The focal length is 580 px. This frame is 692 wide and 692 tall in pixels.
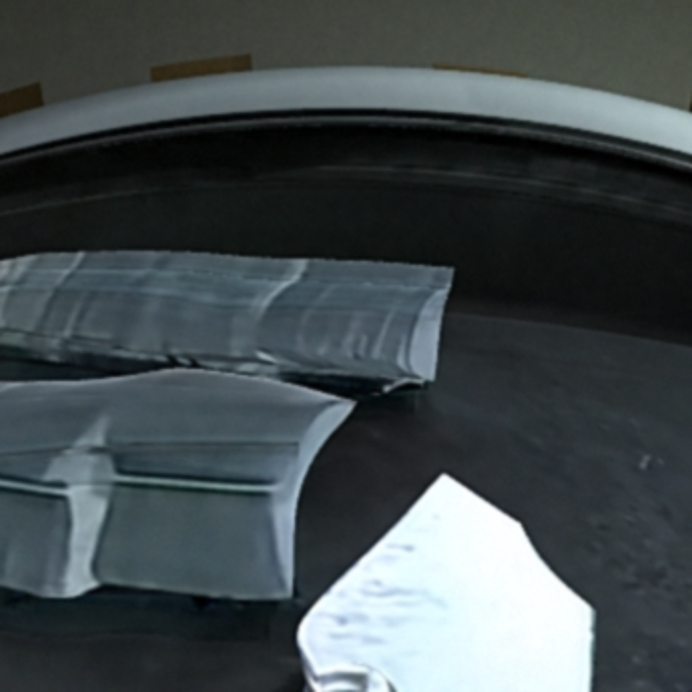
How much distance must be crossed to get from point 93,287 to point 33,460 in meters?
0.24

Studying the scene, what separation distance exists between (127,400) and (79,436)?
32 mm

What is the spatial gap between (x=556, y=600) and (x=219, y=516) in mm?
173

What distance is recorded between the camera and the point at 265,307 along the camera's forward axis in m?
0.44

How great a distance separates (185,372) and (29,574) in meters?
0.15

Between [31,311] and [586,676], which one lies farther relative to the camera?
[31,311]

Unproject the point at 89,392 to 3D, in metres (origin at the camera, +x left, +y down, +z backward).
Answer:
(0.150, 0.020, -0.317)

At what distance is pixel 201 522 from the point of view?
283mm

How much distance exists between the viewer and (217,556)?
0.896 feet

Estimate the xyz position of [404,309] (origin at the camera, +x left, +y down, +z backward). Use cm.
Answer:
(-4.4, -2.8, -44.7)

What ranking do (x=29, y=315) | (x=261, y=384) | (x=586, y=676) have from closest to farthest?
(x=586, y=676) → (x=261, y=384) → (x=29, y=315)

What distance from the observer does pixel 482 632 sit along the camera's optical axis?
180mm

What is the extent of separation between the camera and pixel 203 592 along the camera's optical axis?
26.1cm

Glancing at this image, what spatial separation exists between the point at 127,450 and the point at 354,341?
195 mm

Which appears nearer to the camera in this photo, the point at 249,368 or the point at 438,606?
the point at 438,606

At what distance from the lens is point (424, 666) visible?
0.550 feet

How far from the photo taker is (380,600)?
0.626 feet

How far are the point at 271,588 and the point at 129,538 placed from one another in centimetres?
8.2

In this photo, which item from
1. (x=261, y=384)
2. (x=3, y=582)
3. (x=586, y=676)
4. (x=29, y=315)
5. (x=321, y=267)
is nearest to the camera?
(x=586, y=676)

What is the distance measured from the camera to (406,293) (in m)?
0.44

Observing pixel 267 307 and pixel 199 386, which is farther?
pixel 267 307

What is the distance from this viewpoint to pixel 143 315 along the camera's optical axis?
46.9 cm

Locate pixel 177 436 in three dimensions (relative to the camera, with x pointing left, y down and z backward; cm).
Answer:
(8.4, 4.2, -27.8)
